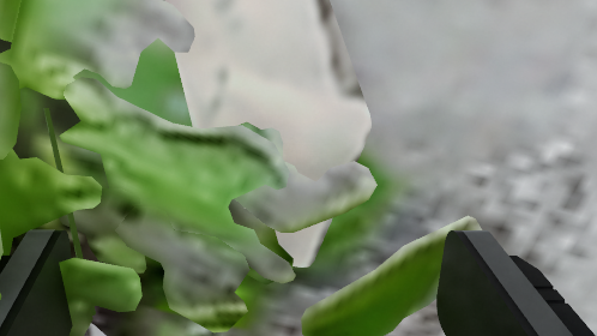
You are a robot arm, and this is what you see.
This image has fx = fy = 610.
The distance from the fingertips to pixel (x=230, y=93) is 56 mm.
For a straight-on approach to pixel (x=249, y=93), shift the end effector 0 mm to the left and 22 mm up.
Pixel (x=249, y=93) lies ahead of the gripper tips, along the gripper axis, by 51 mm.
